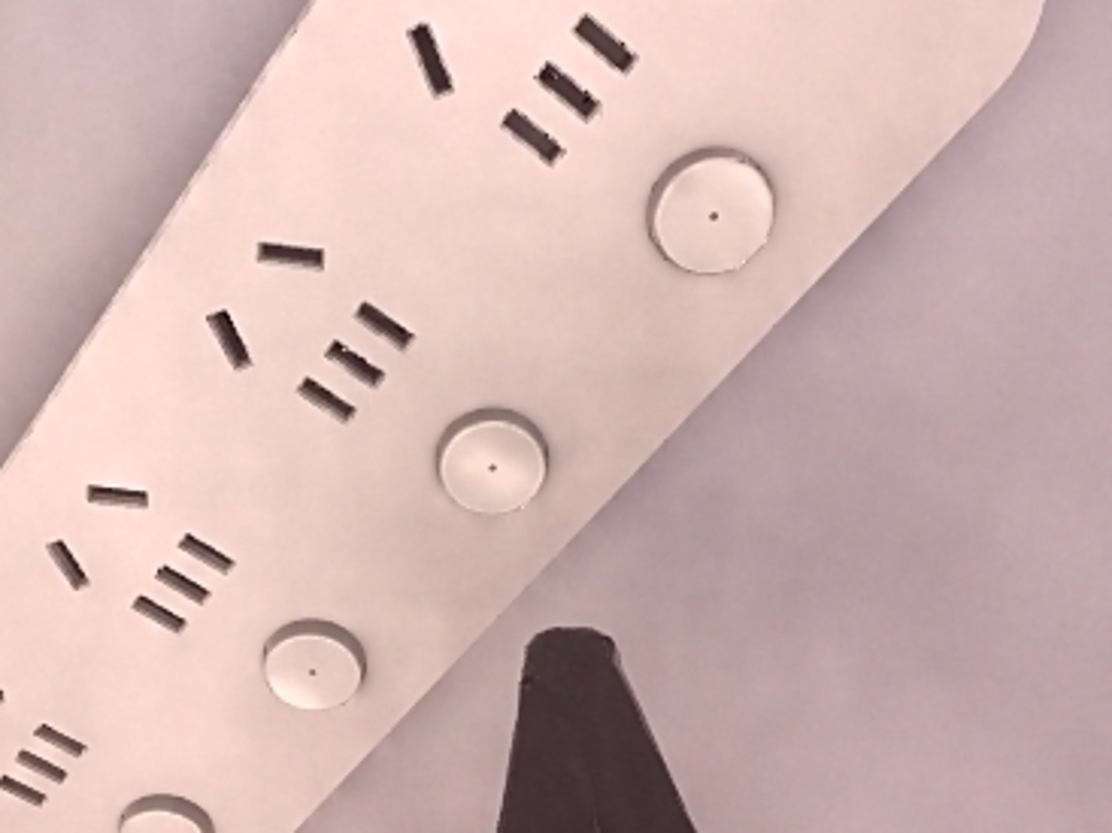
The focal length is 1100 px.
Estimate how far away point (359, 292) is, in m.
0.14
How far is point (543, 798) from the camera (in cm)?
8.7
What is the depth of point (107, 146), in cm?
15.7
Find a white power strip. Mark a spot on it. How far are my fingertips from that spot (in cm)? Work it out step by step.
Where the fingertips would meet: pixel (565, 665), depth ≈ 11.3 cm
White power strip: pixel (510, 225), depth ≈ 13.1 cm
Forward = object depth − fingertip depth = 13.1 − 11.3 = 1.8 cm
Right of the fingertips ≈ -0.5 cm
Down from the fingertips ≈ -4.9 cm
Straight-line distance = √(forward² + right² + down²) = √(1.8² + (-0.5)² + (-4.9)²) = 5.2 cm
